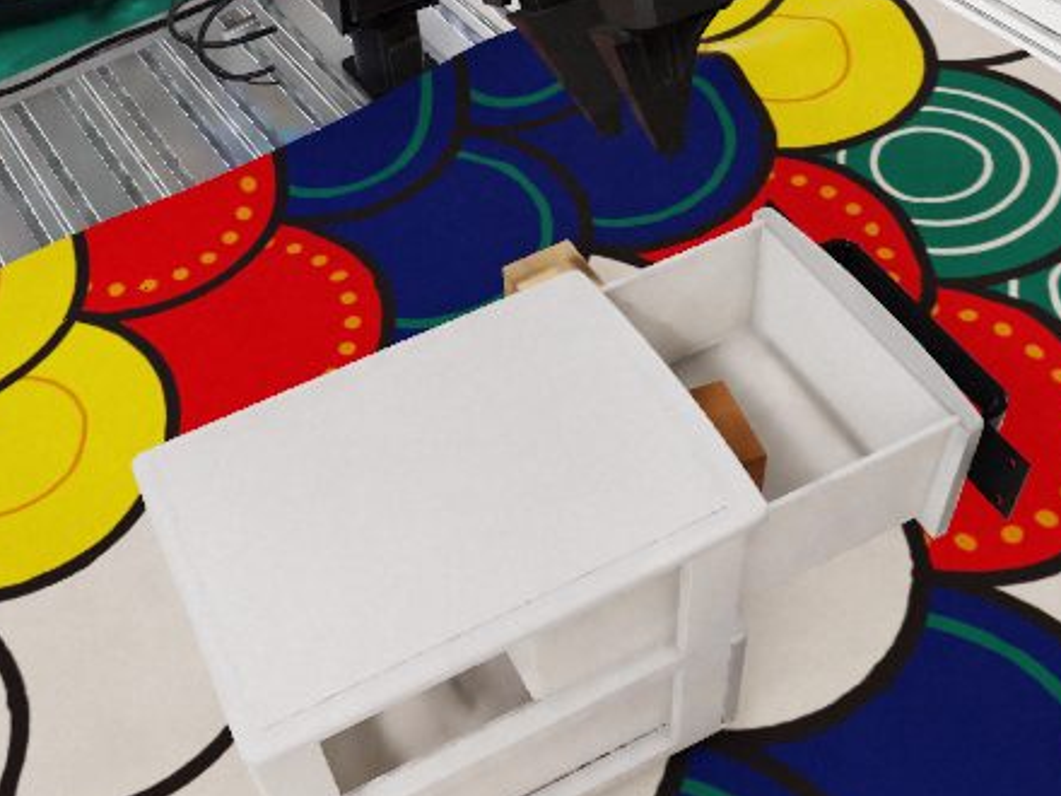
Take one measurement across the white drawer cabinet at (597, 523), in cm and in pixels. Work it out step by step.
Physical span ≈ 25.0 cm
Edges: (484, 306), (707, 735)
Span in the image = √((707 - 484)² + (735 - 306)²) = 483 px
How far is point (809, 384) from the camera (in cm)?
68.9
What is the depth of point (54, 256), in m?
0.962
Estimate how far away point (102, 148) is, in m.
1.085
